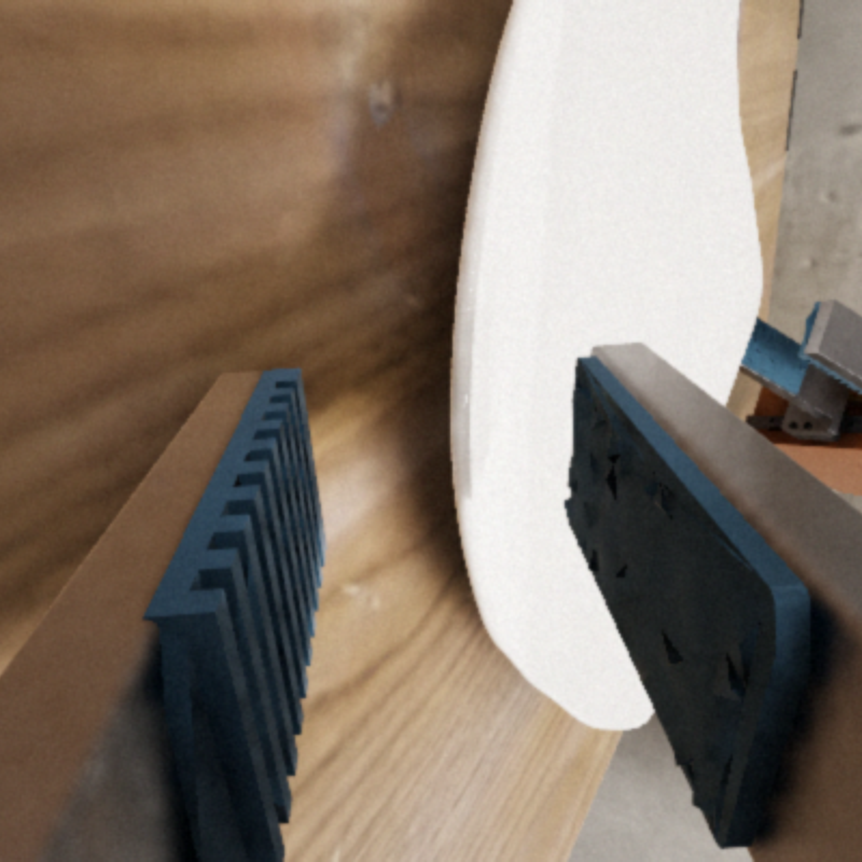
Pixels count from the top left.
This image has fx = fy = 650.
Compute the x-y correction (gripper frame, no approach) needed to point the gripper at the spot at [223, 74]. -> The sideways and vertical offset from the gripper's axis to the spot at [223, 74] is 2.5 cm to the left and 4.1 cm up.
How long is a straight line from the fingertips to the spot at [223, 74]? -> Measured at the fingertips, my distance to the spot at [223, 74] is 5.2 cm.
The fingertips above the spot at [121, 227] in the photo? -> No.
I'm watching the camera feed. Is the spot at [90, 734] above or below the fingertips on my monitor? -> The spot at [90, 734] appears below the fingertips in the camera image.
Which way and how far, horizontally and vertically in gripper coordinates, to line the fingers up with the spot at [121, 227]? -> To center the spot at [121, 227] on the tool axis, the gripper moves 3.4 cm to the left and 2.5 cm up.
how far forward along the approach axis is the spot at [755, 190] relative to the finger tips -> The fingertips would come level with the spot at [755, 190] after a forward move of 34.8 cm.
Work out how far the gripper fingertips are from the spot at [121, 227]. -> The spot at [121, 227] is located 4.3 cm from the end effector's fingertips.
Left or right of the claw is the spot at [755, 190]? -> To center on the spot at [755, 190], the arm must translate right.
